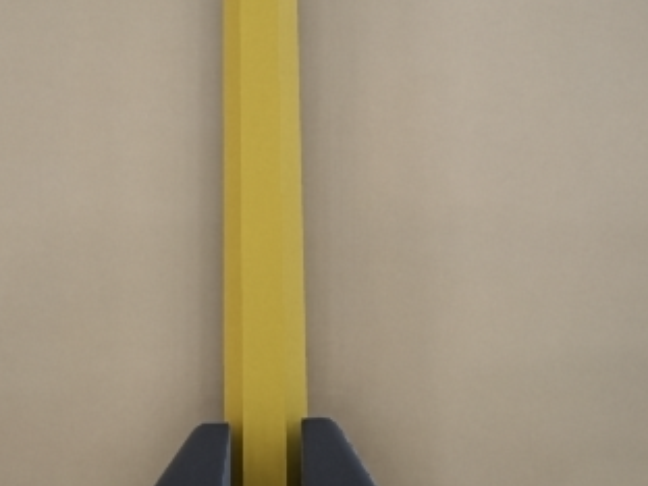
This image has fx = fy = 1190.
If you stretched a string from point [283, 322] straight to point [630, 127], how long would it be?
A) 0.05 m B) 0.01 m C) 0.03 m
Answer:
A
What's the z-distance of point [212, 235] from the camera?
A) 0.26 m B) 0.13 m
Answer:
B
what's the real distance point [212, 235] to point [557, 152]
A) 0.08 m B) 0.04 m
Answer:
B
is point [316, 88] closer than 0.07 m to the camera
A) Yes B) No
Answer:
B
